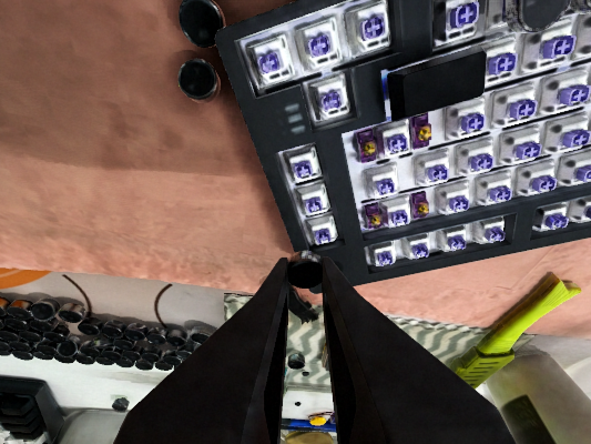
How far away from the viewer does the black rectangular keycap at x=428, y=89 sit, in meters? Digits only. 0.093
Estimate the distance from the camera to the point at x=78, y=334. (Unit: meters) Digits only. 0.243
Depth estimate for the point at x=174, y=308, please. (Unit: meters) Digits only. 0.222
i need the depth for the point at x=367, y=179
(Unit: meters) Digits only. 0.130
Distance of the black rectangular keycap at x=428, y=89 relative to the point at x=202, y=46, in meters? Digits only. 0.088
